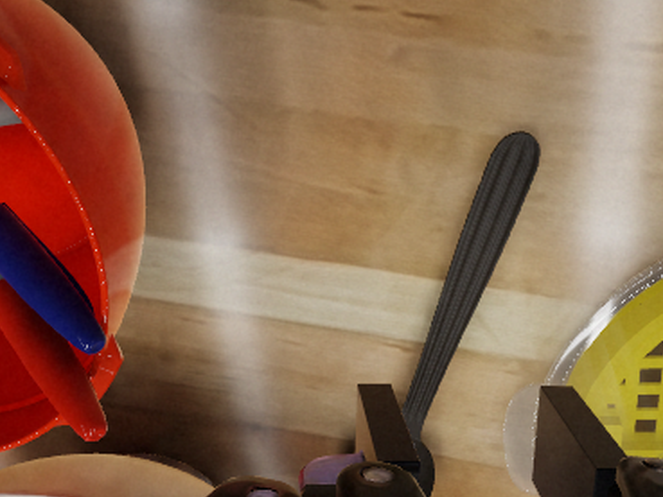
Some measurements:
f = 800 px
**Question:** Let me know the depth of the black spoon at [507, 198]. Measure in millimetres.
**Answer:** 245mm

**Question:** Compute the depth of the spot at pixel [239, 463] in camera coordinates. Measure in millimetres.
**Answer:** 321mm

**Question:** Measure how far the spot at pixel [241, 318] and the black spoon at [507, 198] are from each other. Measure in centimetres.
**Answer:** 10.2cm

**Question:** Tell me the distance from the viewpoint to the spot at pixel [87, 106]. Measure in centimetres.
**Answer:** 18.7cm

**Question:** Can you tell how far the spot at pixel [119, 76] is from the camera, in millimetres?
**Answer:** 243mm

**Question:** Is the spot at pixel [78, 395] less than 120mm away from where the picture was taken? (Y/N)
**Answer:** N

